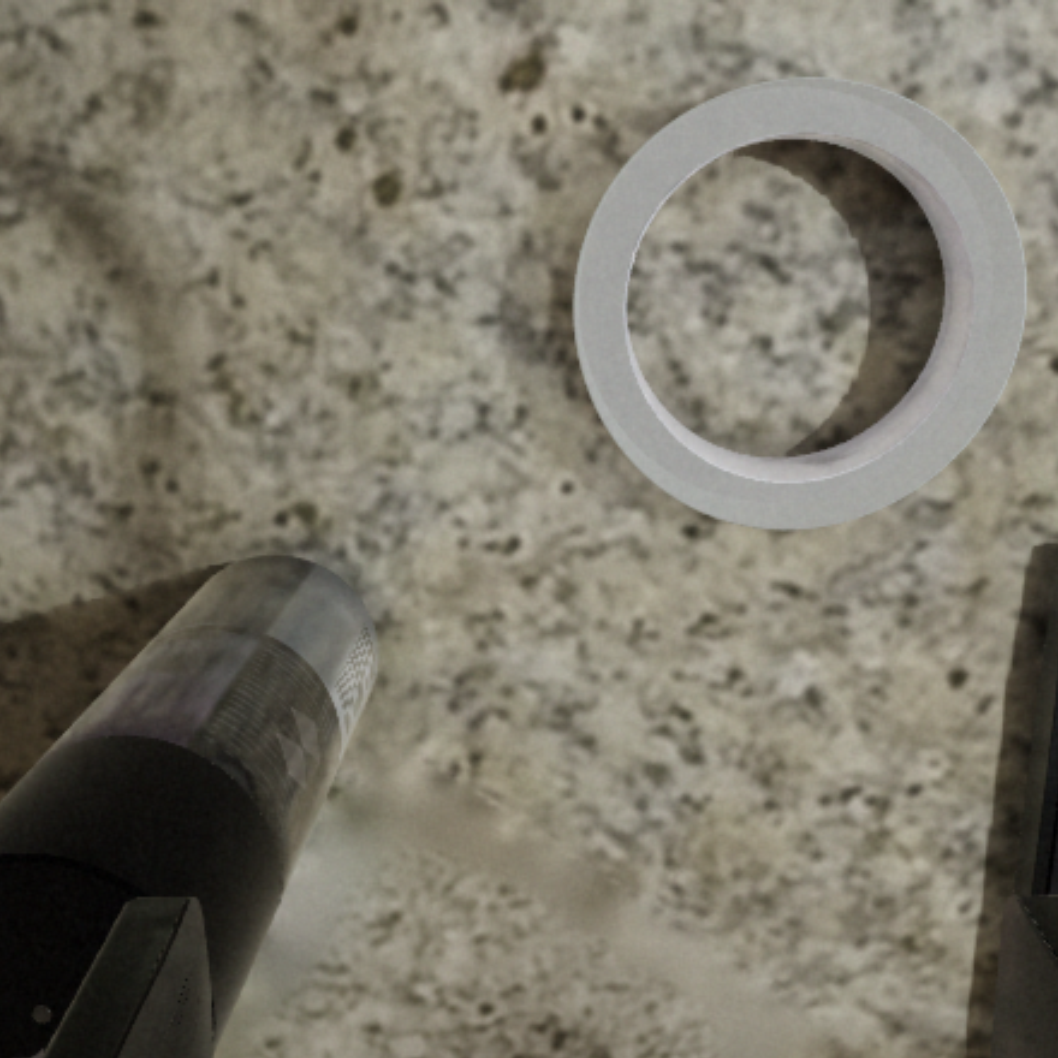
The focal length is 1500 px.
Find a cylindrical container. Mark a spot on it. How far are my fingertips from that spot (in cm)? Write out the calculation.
Where the fingertips would meet: at (595, 927), depth ≈ 16.2 cm
Cylindrical container: at (304, 686), depth ≈ 31.4 cm
Forward = object depth − fingertip depth = 31.4 − 16.2 = 15.2 cm
Right of the fingertips ≈ -5.4 cm
Down from the fingertips ≈ -1.5 cm
Distance = √(forward² + right² + down²) = √(15.2² + (-5.4)² + (-1.5)²) = 16.2 cm
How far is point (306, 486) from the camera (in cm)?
37.8
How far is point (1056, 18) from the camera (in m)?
0.341
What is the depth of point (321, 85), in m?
0.352
